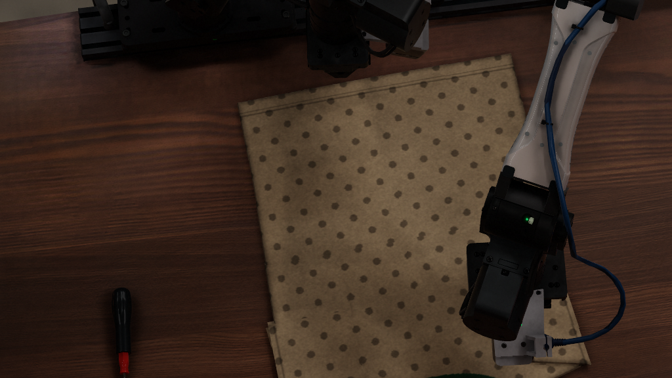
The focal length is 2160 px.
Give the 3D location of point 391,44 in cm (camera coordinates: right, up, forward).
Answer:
(5.7, 14.8, 221.3)

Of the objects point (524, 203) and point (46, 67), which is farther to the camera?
point (46, 67)

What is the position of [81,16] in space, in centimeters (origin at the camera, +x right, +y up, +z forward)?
(-29.8, 20.2, 253.0)

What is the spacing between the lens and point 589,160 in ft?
8.016

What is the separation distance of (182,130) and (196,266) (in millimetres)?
167

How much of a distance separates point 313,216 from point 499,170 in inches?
8.50

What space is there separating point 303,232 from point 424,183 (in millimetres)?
148

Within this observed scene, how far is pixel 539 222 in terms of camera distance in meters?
2.091

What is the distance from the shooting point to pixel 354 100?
2.478 m

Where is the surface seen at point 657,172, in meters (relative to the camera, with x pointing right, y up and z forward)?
(0.362, 0.019, 2.434)

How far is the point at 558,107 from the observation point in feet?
6.819

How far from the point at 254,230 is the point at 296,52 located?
0.735 ft

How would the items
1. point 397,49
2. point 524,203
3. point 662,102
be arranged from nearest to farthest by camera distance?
point 524,203
point 397,49
point 662,102

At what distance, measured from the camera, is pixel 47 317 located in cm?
240.3

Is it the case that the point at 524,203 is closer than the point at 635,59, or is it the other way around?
the point at 524,203

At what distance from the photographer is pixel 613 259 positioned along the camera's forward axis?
2398 millimetres

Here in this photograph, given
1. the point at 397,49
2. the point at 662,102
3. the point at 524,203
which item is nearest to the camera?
the point at 524,203

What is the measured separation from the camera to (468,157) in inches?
96.27

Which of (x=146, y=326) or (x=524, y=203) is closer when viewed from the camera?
(x=524, y=203)

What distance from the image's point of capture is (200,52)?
2.516 metres

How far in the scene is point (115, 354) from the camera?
2.383 meters

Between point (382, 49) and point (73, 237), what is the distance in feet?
1.370

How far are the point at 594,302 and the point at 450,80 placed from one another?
0.311 m
